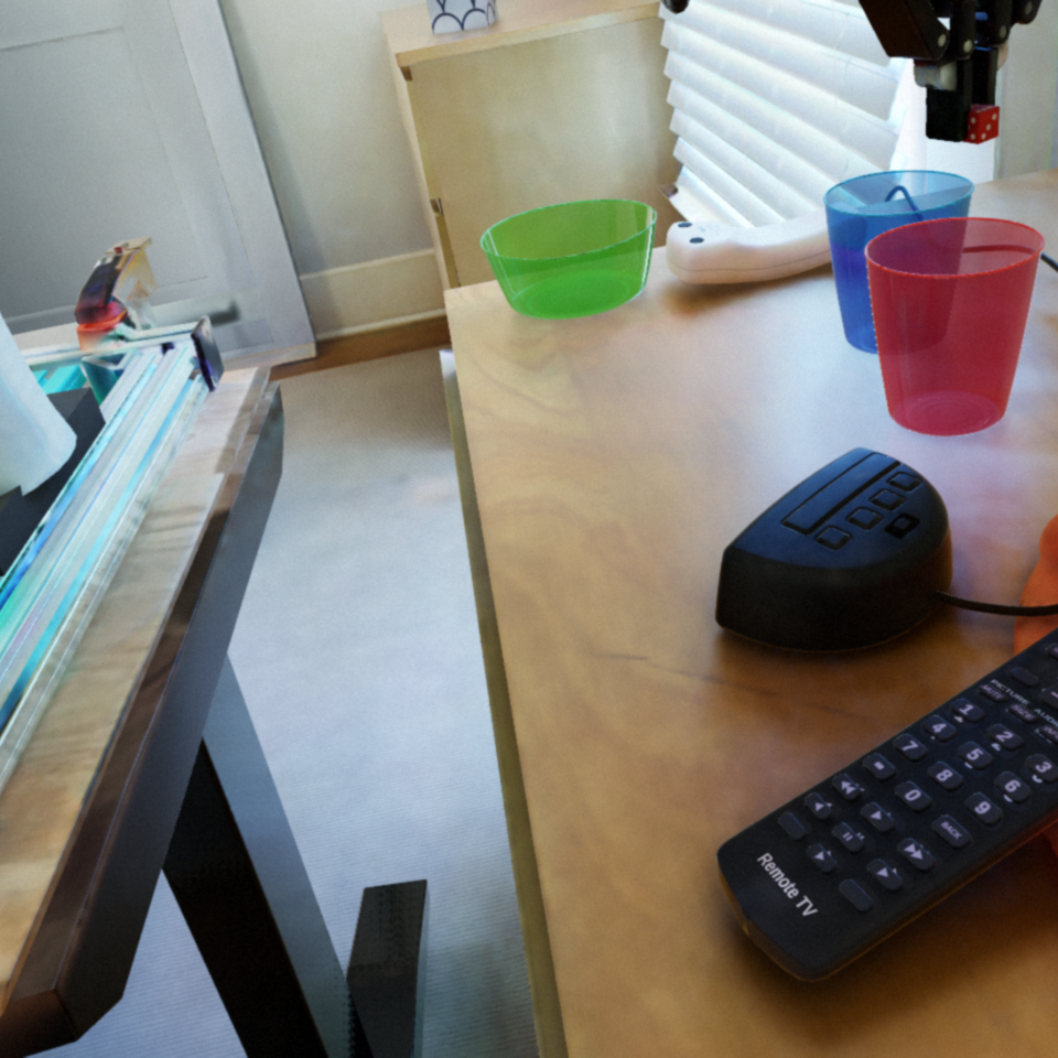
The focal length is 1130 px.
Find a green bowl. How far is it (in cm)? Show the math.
Position in the image: (526, 252)
Edges: (493, 273), (652, 246)
Span in the image = √((652 − 493)² + (273 − 246)²) = 161 px
Real span ≈ 10.5 cm
Distance = focal length × real span / span in the image = 1130 × 10.5 / 161 = 73.7 cm
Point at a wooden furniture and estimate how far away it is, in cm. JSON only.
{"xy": [414, 122], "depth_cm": 193.3}
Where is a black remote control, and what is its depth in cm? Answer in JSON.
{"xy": [851, 837], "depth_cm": 31.1}
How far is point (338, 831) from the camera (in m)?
1.44
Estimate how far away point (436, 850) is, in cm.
138.9
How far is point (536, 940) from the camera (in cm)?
38.3
